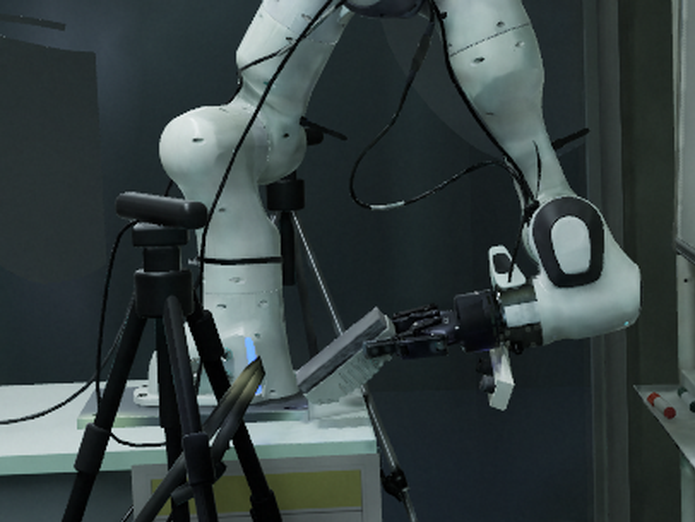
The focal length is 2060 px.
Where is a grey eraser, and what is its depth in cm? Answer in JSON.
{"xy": [332, 370], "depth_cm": 257.3}
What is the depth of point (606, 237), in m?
2.533
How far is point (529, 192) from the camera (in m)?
2.579
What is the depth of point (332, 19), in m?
2.622
